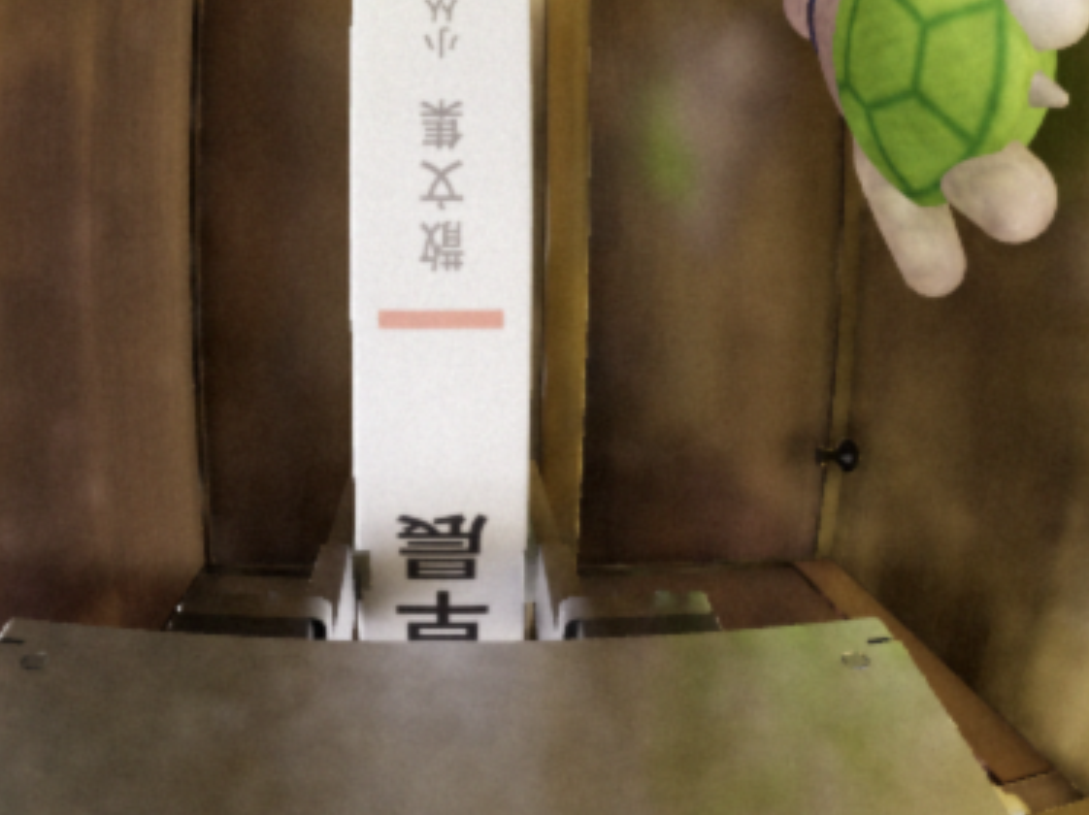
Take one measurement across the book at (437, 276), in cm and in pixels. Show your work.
Actual size ≈ 3.6 cm
Edges: (353, 276), (532, 276)
Size in the image = 532 - 353 = 179 px
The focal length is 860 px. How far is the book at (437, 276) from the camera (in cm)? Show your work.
Distance from the camera = focal length · actual size / size in the image = 860 · 3.6 / 179 = 17.3 cm
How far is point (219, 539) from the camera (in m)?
0.597
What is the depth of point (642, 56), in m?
0.547
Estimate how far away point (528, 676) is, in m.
0.117
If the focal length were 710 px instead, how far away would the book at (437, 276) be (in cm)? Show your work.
Distance from the camera = focal length · actual size / size in the image = 710 · 3.6 / 179 = 14.3 cm
